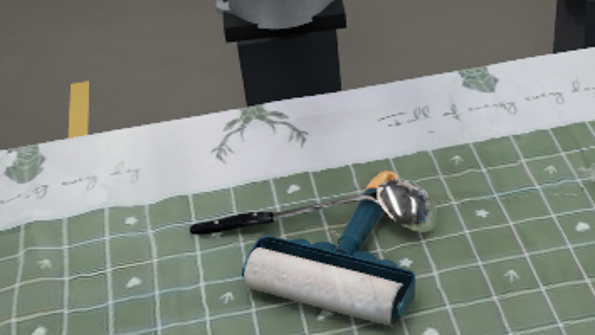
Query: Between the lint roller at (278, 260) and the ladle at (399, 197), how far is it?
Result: The ladle at (399, 197) and the lint roller at (278, 260) sit about 0.151 meters from each other.
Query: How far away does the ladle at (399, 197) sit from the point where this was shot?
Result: The distance from the camera to the ladle at (399, 197) comes out to 1.089 meters.
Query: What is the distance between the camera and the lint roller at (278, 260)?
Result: The camera is separated from the lint roller at (278, 260) by 1.036 meters.
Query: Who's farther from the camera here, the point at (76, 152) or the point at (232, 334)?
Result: Of the point at (76, 152) and the point at (232, 334), the more remote from the camera is the point at (76, 152).
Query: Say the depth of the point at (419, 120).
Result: The distance from the camera to the point at (419, 120) is 1.262 meters.
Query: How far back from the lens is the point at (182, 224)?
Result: The distance between the lens and the point at (182, 224) is 1.158 meters.
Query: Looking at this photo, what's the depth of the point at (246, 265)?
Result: The point at (246, 265) sits 1.043 meters from the camera.
